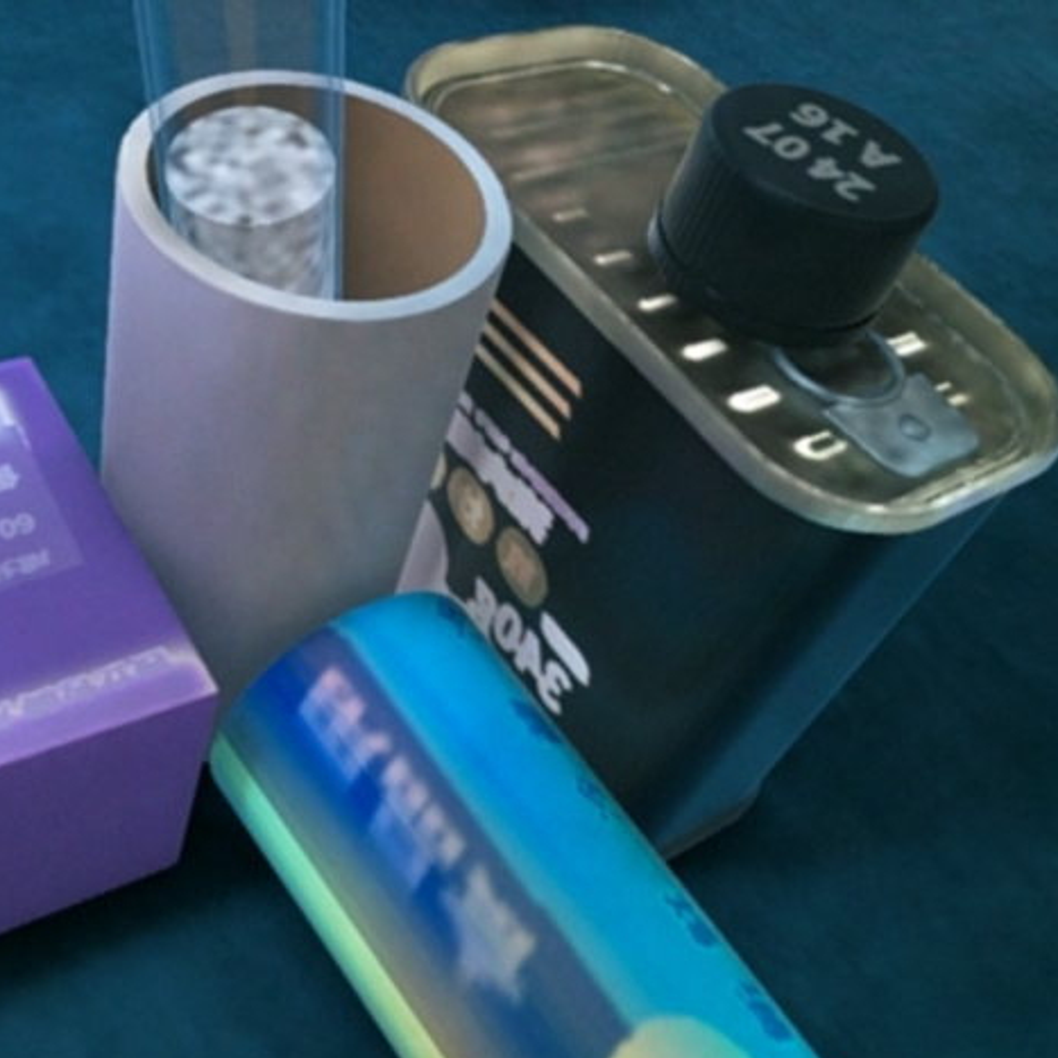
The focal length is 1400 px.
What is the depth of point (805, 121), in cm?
17.1
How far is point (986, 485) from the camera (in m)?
0.162
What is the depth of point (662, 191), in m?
0.195
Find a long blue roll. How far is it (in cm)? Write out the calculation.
Location: (442, 764)
Opposite edges: (373, 1018), (627, 817)
Size in the image = √((627 − 373)² + (1018 − 817)²) = 324 px
Actual size ≈ 4.2 cm
Depth = focal length × actual size ÷ size in the image = 1400 × 4.2 ÷ 324 = 18.1 cm
